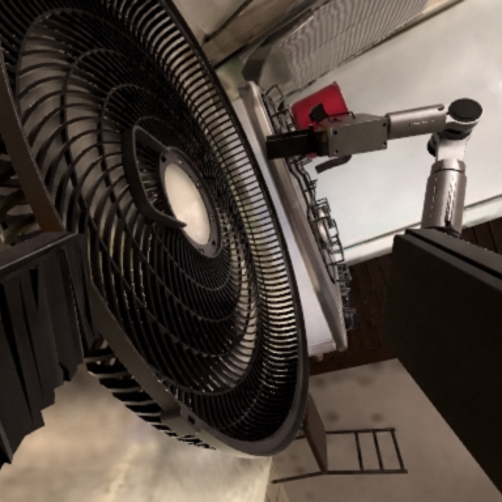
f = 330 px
Compared with the jaws, the black round fan guard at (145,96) is off to the left.
To line the gripper up with the surface at (301,335), it needs to move 0.095 meters to the right.
Relative to the end effector, the surface at (144,324) falls on the left.
Aiming the tool tip at the surface at (143,113) without moving forward requires 0.098 meters to the left and 0.068 meters up.
To be level with the black round fan guard, the gripper must still advance 0.318 meters.
Ignoring sideways offset, the surface at (143,113) is ahead of the fingertips along the approach axis by 0.297 meters.
The fingertips would draw level with the surface at (301,335) after a forward move of 0.350 meters.
